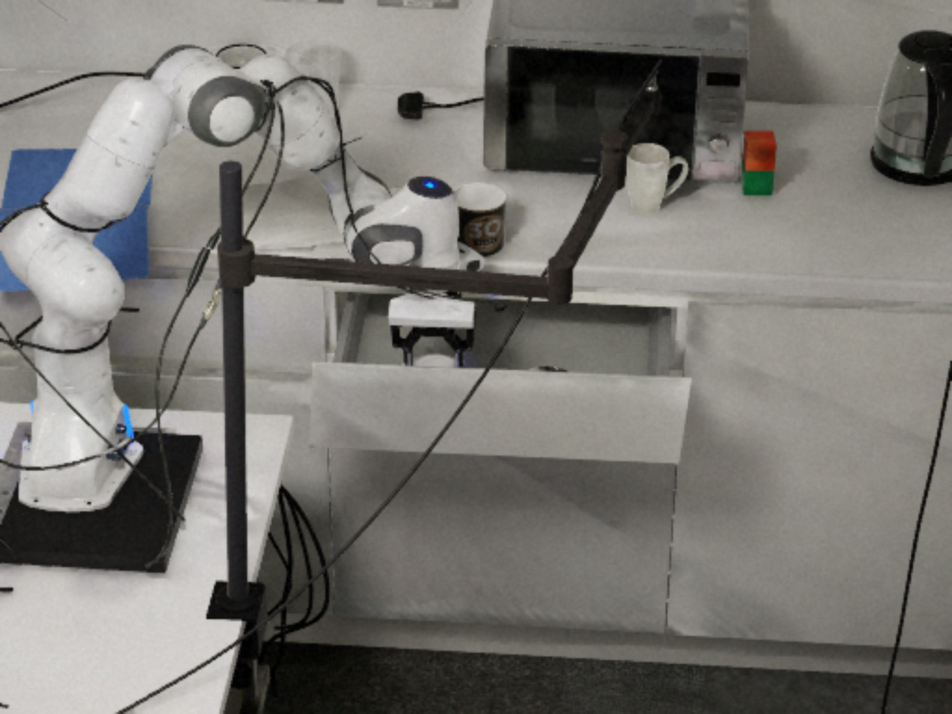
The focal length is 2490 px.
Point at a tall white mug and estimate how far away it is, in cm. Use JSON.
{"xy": [644, 171], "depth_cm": 411.1}
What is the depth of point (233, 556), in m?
3.498
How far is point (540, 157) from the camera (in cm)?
423.3
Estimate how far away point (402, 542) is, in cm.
439.6
